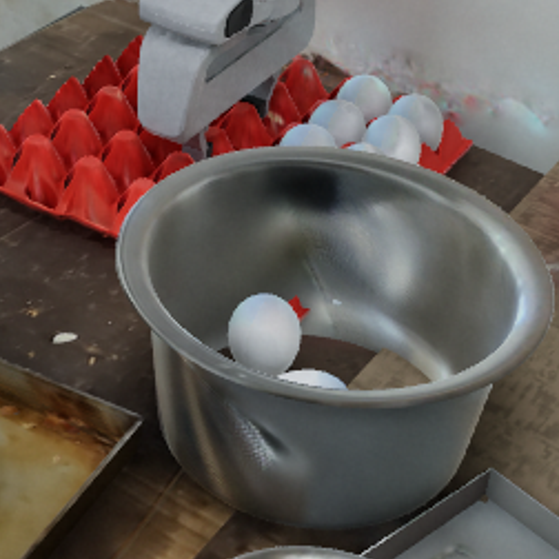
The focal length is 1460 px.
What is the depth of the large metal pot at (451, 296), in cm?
83.7
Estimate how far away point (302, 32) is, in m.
1.12
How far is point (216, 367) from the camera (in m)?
0.74
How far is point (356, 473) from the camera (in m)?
0.79
